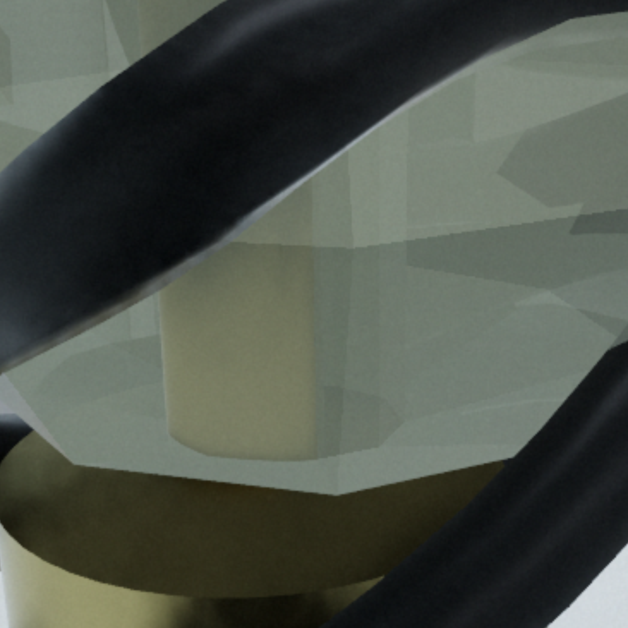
What is the depth value of the table lamp at x=541, y=69? Reply in plain English. Maybe 41 mm.
What's the 3D distance the table lamp at x=541, y=69 to the surface at x=273, y=587? Reply in plain English. Around 23 mm, point to point.
Looking at this photo, what's the depth of the surface at x=54, y=462? Reply in plain English. Roughly 62 mm from the viewpoint.
